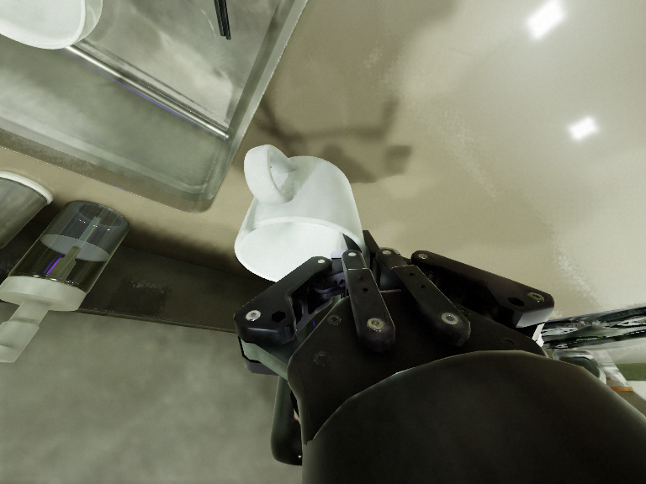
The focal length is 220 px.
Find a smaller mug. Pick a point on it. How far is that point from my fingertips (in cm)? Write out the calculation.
Where the fingertips would meet: at (354, 242), depth ~ 17.3 cm
Smaller mug: at (305, 201), depth ~ 12.7 cm
Ahead = object depth - fingertip depth = 12.7 - 17.3 = -4.6 cm
Right of the fingertips ~ -3.4 cm
Down from the fingertips ~ -2.4 cm
Straight-line distance = sqrt(ahead**2 + right**2 + down**2) = sqrt((-4.6)**2 + (-3.4)**2 + (-2.4)**2) = 6.2 cm
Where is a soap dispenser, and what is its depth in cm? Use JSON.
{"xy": [92, 234], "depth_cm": 25.3}
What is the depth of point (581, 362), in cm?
114.3
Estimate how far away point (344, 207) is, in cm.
13.8
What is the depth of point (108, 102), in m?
0.296
